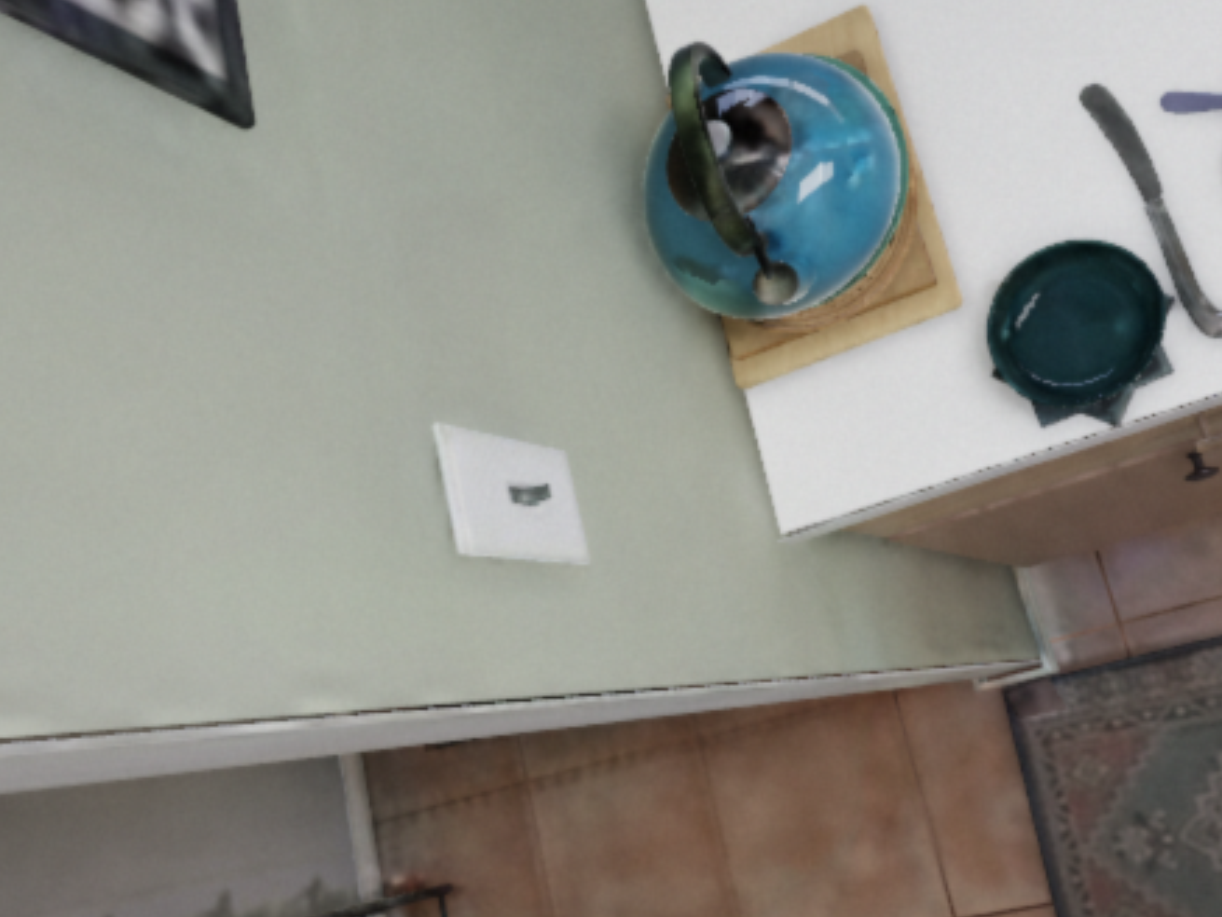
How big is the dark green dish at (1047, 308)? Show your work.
Physical size ≈ 12.8 cm
Edge pixels: (987, 322), (1166, 322)
Size in the image = 1166 - 987 = 179 px
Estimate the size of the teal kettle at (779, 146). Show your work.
Physical size ≈ 20.5 cm
Edge pixels: (738, 318), (802, 54)
Size in the image = sqrt((802 - 738)^2 + (318 - 54)^2) = 272 px
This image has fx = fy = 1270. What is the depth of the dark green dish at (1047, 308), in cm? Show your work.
Depth = focal length * physical size / size in the image = 1270 * 12.8 / 179 = 90.8 cm
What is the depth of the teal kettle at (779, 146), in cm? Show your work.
Depth = focal length * physical size / size in the image = 1270 * 20.5 / 272 = 95.7 cm
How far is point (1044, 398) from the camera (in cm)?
93.8
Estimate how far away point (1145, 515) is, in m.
1.556
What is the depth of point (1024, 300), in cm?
97.2
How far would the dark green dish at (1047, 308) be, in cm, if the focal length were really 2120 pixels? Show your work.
Depth = focal length * physical size / size in the image = 2120 * 12.8 / 179 = 151.6 cm
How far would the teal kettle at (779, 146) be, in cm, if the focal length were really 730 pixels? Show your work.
Depth = focal length * physical size / size in the image = 730 * 20.5 / 272 = 55.0 cm
